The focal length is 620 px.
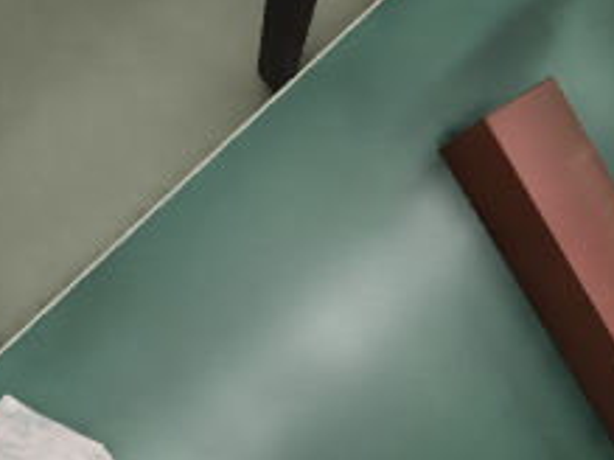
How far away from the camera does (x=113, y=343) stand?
0.210 meters

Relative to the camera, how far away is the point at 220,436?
21.0 centimetres

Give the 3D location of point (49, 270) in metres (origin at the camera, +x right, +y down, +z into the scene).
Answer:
(-0.392, 0.067, 0.913)

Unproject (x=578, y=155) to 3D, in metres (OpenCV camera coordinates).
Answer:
(0.083, -0.021, 0.203)

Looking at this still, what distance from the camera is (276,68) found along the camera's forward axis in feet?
2.949

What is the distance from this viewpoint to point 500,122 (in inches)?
7.92

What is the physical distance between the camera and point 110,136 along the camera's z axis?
0.954m

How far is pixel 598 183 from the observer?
0.664 feet

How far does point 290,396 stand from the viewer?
8.49 inches

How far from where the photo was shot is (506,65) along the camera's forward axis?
0.243 m

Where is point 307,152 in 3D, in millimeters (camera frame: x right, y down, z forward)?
(-1, -25, 229)

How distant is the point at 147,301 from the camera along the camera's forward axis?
0.214m
